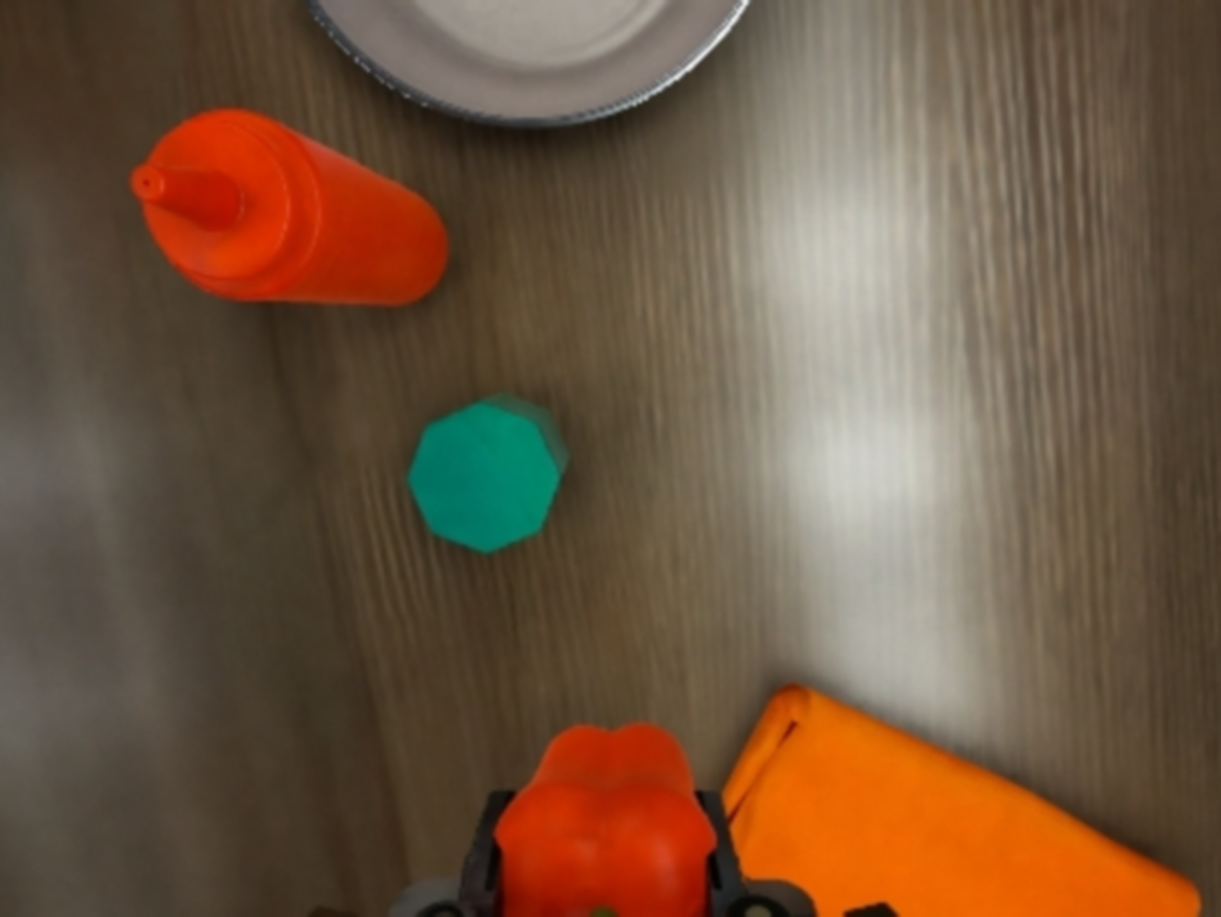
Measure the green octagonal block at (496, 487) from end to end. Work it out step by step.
True span ≈ 3.7 cm
Edges: (463, 409), (518, 539)
Apparent span = sqrt((518 - 463)^2 + (539 - 409)^2) = 141 px
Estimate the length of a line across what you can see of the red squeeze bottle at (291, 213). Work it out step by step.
True span ≈ 3.5 cm
Edges: (248, 300), (325, 146)
Apparent span = sqrt((325 - 248)^2 + (300 - 146)^2) = 172 px
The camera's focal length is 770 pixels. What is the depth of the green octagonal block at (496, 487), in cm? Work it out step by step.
Depth = focal length * true span / apparent span = 770 * 3.7 / 141 = 20.2 cm
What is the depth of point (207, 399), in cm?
23.7
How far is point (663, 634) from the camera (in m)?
0.25
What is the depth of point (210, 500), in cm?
24.1
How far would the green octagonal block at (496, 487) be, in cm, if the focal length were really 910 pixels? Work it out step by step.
Depth = focal length * true span / apparent span = 910 * 3.7 / 141 = 23.9 cm
